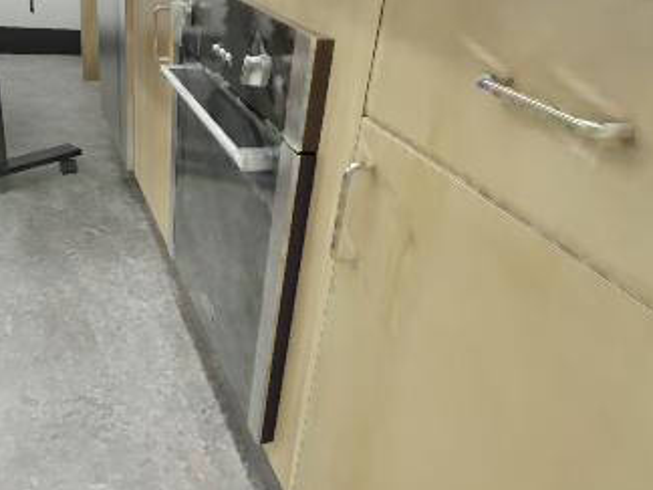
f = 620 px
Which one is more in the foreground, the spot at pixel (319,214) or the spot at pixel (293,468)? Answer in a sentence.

Out of the spot at pixel (319,214) and the spot at pixel (293,468), closest to the camera is the spot at pixel (319,214).

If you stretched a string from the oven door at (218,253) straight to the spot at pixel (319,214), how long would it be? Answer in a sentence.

Between the oven door at (218,253) and the spot at pixel (319,214), the distance is 34.2cm.

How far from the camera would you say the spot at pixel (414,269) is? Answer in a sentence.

Along the camera's viewing axis, the spot at pixel (414,269) is 54.6cm out.

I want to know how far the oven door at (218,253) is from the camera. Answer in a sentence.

Along the camera's viewing axis, the oven door at (218,253) is 100.2cm out.

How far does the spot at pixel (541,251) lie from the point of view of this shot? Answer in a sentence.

The distance between the lens and the spot at pixel (541,251) is 41.6cm.

